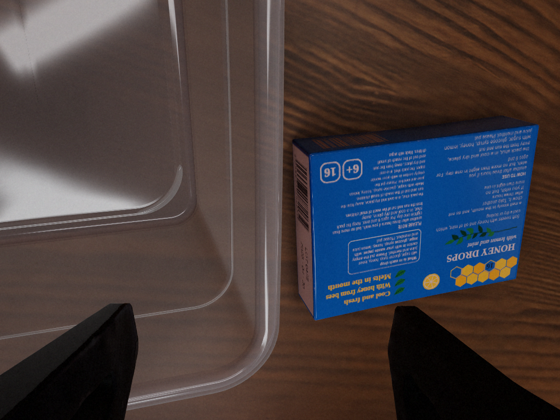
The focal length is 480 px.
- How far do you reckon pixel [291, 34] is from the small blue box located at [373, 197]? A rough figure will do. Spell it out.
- eight centimetres
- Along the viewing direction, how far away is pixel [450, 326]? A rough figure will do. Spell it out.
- twenty-nine centimetres
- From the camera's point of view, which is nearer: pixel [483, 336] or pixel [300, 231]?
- pixel [300, 231]
